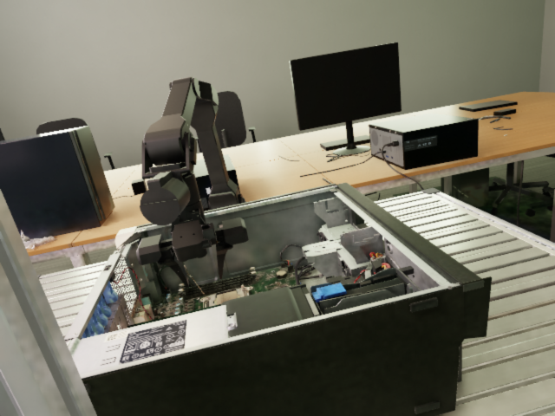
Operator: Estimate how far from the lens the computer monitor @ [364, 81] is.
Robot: 1.85 m
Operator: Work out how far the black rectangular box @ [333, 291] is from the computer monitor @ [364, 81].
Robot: 1.63 m
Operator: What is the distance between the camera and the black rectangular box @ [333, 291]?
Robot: 0.43 m
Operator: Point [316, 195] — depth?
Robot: 0.77 m
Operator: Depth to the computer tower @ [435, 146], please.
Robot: 1.50 m
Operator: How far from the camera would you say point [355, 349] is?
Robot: 0.39 m
